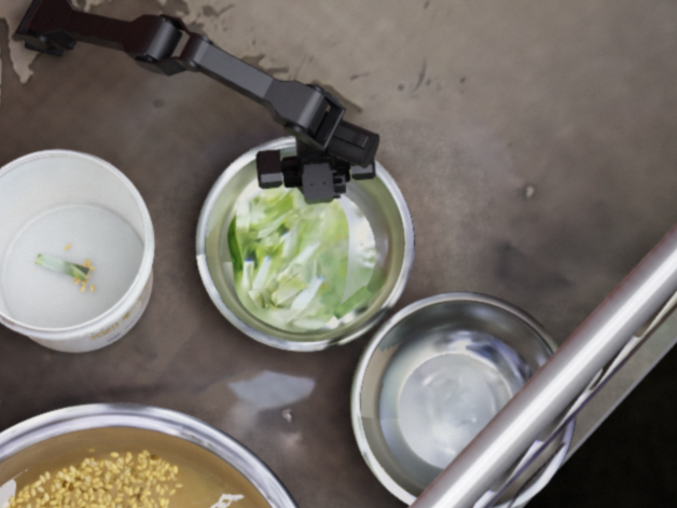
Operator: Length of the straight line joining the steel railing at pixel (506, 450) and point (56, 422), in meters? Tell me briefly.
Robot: The 3D distance between the steel railing at pixel (506, 450) and point (56, 422) comes to 1.04 metres.
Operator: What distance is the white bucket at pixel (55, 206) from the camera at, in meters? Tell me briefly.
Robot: The white bucket at pixel (55, 206) is at a depth of 3.26 metres.
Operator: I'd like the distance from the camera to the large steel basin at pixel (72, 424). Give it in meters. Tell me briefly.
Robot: Measured from the camera, the large steel basin at pixel (72, 424) is 3.00 metres away.
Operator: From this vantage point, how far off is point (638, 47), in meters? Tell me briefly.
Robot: Point (638, 47) lies at roughly 3.34 metres from the camera.
